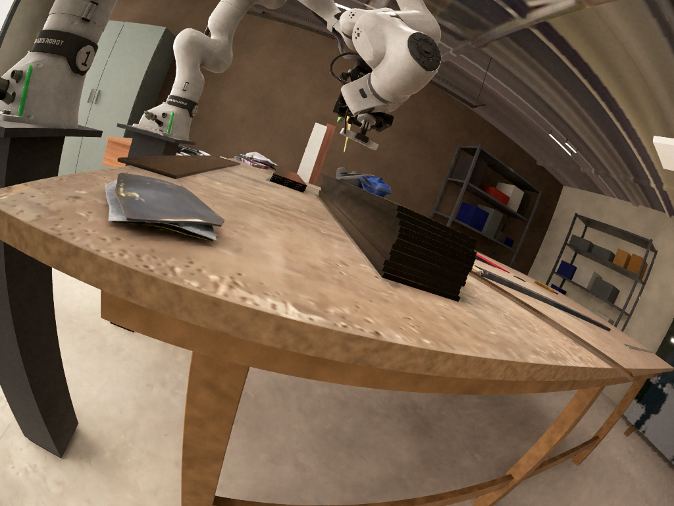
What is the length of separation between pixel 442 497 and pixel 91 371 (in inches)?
46.31

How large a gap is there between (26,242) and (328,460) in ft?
3.410

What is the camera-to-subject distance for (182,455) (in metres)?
0.296

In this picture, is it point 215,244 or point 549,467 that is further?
point 549,467

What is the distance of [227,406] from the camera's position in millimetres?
277

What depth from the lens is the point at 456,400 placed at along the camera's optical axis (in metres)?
1.432

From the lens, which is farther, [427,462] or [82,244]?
[427,462]

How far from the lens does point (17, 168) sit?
0.729 feet

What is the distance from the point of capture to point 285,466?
0.748 metres

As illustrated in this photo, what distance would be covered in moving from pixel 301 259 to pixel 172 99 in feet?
3.102

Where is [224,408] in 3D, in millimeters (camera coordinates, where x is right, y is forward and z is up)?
(-126, 277, -173)

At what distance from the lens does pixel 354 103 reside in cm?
49.6

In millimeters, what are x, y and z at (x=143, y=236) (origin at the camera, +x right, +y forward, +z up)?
(-106, 136, 9)

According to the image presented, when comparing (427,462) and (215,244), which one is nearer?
(215,244)

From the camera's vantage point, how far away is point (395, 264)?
0.245 meters

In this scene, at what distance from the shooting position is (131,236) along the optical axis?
129 millimetres

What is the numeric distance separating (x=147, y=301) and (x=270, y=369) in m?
0.137
